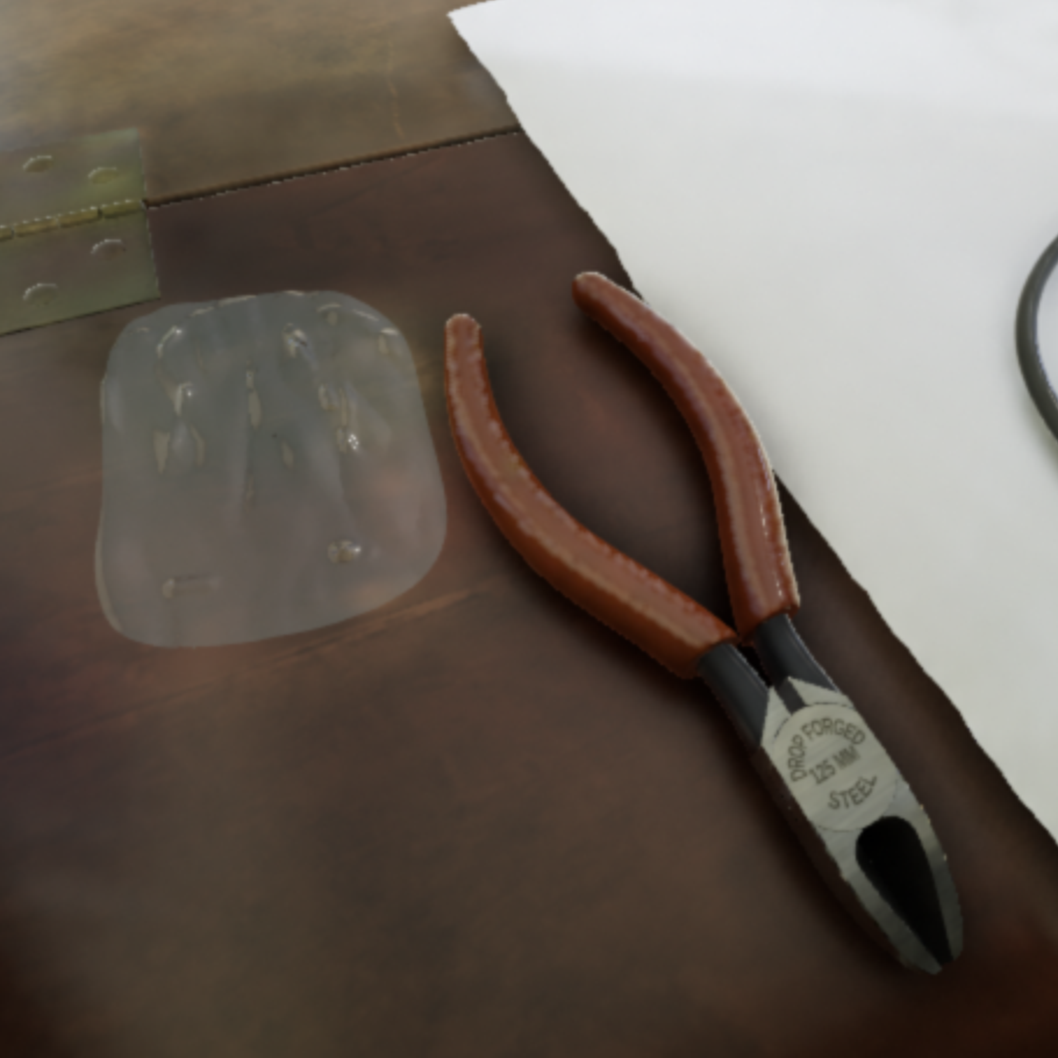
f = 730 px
Input: Quick one: depth of the pliers @ (x=835, y=817)? In meters, please. Tell me briefly.
Output: About 0.093 metres from the camera.
Input: For a 0.071 metres opening, is the clear wrapper @ (x=226, y=515) narrow enough? Yes or no?
Output: Yes
Input: Let me know the depth of the clear wrapper @ (x=226, y=515). In meters, please. Tell me briefly.
Output: 0.121 metres or so.
